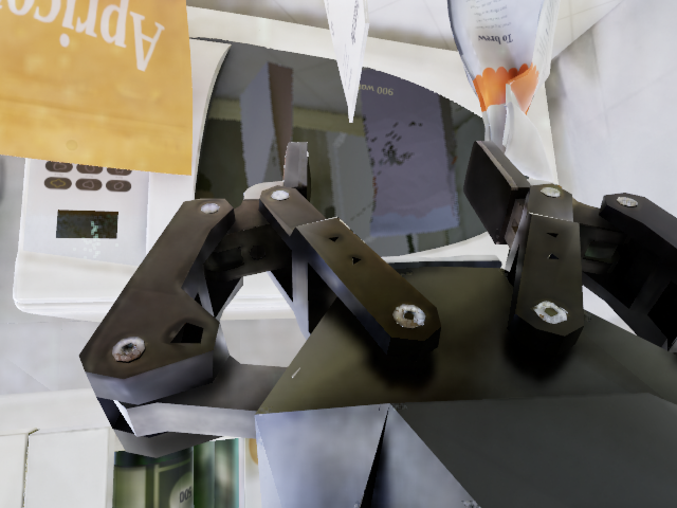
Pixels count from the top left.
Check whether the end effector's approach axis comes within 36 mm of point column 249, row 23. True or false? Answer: false
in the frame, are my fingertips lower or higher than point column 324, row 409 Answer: higher
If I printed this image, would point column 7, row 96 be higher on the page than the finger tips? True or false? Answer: true
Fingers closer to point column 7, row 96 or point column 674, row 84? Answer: point column 7, row 96
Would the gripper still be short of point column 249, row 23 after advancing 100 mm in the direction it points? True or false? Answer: true
